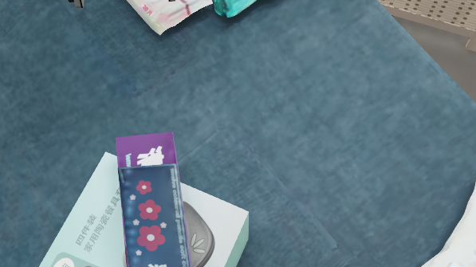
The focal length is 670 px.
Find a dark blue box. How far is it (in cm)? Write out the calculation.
Position in the image: (164, 221)
Edges: (128, 261), (188, 254)
Size in the image = √((188 − 128)² + (261 − 254)²) = 60 px
Real size ≈ 5.2 cm
Depth = focal length × real size ÷ size in the image = 670 × 5.2 ÷ 60 = 58.1 cm
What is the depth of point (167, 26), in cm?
85.2
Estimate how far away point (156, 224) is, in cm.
60.2
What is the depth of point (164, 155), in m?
0.662
